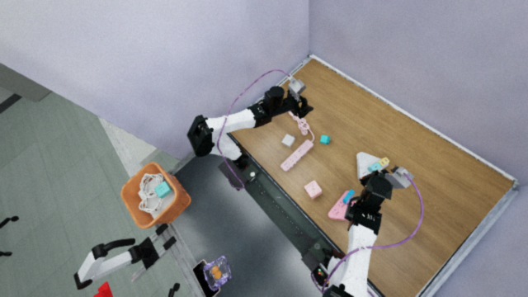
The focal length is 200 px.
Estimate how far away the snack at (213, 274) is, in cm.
84.4
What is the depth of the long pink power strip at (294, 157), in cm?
107.6
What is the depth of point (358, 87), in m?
1.130
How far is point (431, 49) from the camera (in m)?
0.741
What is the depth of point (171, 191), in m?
0.959
